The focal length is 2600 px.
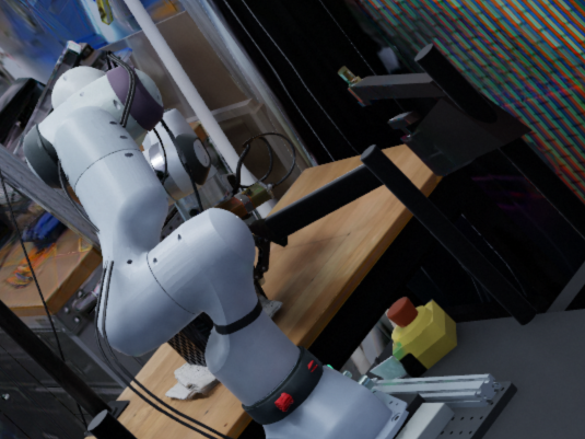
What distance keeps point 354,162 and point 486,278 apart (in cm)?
98.4

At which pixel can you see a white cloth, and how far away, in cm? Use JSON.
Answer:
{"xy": [187, 382], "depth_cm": 424.5}

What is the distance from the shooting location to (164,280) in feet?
11.568

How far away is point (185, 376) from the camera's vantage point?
168.31 inches

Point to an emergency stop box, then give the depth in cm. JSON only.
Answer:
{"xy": [418, 354], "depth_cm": 374.2}

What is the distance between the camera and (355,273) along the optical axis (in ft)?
13.418

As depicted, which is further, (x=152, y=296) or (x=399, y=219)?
(x=399, y=219)

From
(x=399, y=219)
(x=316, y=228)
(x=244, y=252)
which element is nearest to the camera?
(x=244, y=252)

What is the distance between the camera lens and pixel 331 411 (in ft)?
11.647

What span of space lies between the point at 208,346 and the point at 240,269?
0.137 m

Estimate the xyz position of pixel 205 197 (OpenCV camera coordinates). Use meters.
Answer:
(-0.142, -0.035, 4.218)

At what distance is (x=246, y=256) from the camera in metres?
3.526

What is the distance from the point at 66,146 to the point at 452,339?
618 millimetres

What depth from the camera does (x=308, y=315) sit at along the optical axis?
4.092 m

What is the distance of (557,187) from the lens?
3.628m

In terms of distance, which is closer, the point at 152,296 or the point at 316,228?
the point at 152,296

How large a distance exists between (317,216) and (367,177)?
0.128 m

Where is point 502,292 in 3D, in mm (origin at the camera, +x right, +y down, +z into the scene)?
(290, 101, 3587)

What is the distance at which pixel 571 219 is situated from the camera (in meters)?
3.647
